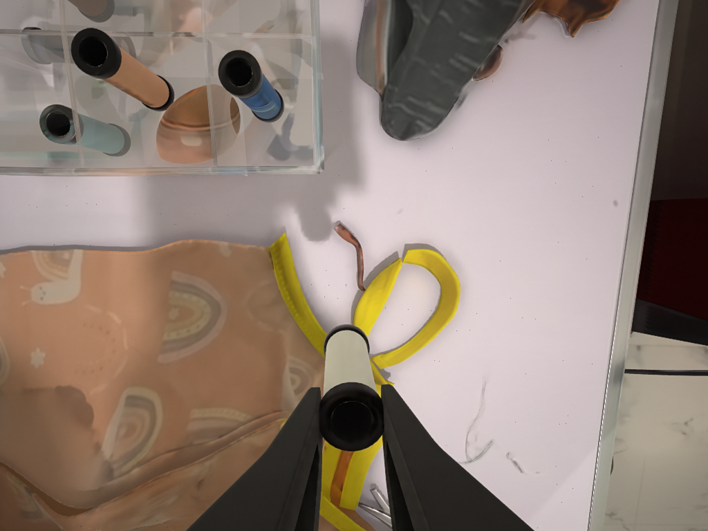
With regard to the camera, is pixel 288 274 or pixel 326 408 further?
pixel 288 274

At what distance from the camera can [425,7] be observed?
0.610ft

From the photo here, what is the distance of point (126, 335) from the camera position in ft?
0.713

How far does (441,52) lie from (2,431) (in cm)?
34.0

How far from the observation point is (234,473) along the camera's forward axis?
227mm

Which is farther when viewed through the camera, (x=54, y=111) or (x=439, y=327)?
(x=439, y=327)

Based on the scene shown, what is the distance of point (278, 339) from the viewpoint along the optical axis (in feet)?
0.736

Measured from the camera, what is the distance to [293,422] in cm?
8.2

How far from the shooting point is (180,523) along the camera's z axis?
0.765 ft

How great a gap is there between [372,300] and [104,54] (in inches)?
7.03

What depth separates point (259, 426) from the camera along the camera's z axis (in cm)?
23.1

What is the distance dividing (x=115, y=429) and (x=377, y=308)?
16.8cm

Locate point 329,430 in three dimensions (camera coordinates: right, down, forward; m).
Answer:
(-0.007, 0.044, 0.098)

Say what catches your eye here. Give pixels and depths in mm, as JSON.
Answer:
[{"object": "reddish-brown bent strip", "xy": [359, 260], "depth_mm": 219}, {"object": "peach thread spool", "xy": [119, 68], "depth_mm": 156}, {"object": "cream thread spool", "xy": [346, 397], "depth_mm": 96}, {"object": "blue thread spool", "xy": [241, 63], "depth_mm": 161}]

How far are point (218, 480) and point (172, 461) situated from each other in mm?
31

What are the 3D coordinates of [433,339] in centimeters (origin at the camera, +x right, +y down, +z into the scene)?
(5.0, 4.6, 22.7)

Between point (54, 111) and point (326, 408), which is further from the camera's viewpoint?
point (54, 111)

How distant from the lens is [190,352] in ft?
0.724
